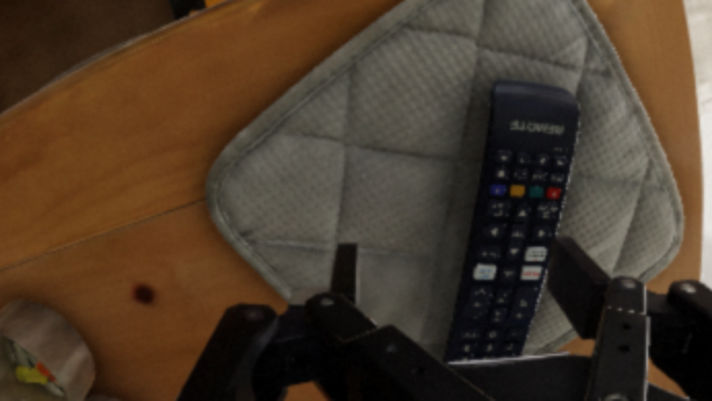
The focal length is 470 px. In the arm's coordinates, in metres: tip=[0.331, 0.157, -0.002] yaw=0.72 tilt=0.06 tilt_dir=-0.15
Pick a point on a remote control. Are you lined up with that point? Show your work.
Remote control: at (525, 142)
Where the gripper would land: (431, 206)
Offset right in the picture ≈ 0.037 m
Offset up in the picture ≈ 0.035 m
Picture right, in the arm's axes = (cos(yaw), sin(yaw)) = (cos(0.72), sin(0.72)) = (0.752, 0.659)
Picture up, in the arm's axes = (-sin(yaw), cos(yaw)) = (-0.659, 0.752)
Move = offset right × picture right + offset up × picture up = 0.037 × (0.752, 0.659) + 0.035 × (-0.659, 0.752) = (0.005, 0.051) m
New position = tip + move = (0.331, 0.157) + (0.005, 0.051) = (0.336, 0.208) m
Length of the move = √(0.005² + 0.051²) = 0.051 m
Lined up (within 0.02 m)? 0.051 ≥ 0.02, so no
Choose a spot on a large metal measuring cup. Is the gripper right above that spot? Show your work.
Large metal measuring cup: at (56, 340)
Where the gripper would land: (431, 206)
Offset right in the picture ≈ -0.223 m
Offset up in the picture ≈ -0.081 m
Picture right, in the arm's axes = (cos(yaw), sin(yaw)) = (cos(0.72), sin(0.72)) = (0.752, 0.659)
Picture up, in the arm's axes = (-sin(yaw), cos(yaw)) = (-0.659, 0.752)
Move = offset right × picture right + offset up × picture up = -0.223 × (0.752, 0.659) + (-0.081) × (-0.659, 0.752) = (-0.114, -0.208) m
New position = tip + move = (0.331, 0.157) + (-0.114, -0.208) = (0.217, -0.051) m
Length of the move = √((-0.114)² + (-0.208)²) = 0.237 m
Lined up (within 0.02 m)? 0.237 ≥ 0.02, so no
